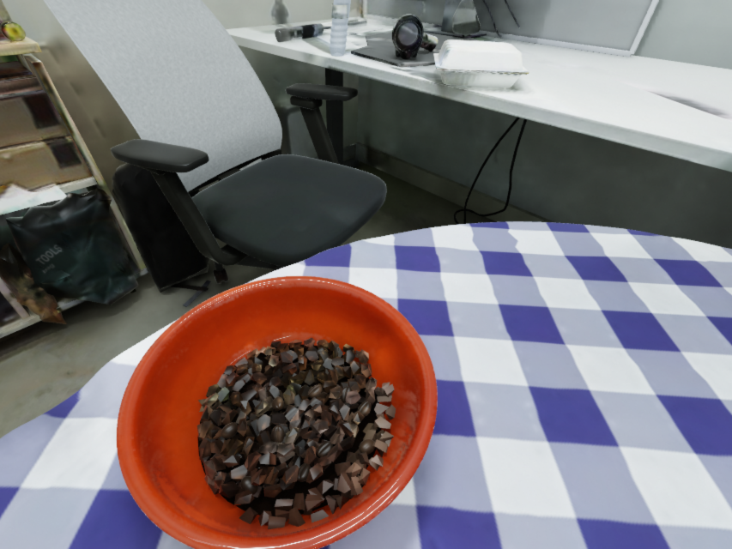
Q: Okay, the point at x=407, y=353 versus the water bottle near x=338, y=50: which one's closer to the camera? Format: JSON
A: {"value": "point at x=407, y=353"}
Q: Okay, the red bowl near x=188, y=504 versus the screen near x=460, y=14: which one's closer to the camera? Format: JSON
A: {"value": "red bowl"}
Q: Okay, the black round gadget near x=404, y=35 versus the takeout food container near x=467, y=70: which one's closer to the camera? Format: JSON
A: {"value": "takeout food container"}
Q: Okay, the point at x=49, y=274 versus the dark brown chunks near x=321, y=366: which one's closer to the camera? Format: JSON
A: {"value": "dark brown chunks near x=321, y=366"}
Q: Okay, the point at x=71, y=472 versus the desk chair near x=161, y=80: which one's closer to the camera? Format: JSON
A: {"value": "point at x=71, y=472"}
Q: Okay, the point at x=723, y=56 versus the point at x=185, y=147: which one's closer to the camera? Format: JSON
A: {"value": "point at x=185, y=147"}
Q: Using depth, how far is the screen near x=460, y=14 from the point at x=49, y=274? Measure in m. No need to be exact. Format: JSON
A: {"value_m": 1.54}
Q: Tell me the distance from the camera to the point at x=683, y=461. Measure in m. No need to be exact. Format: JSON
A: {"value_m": 0.23}
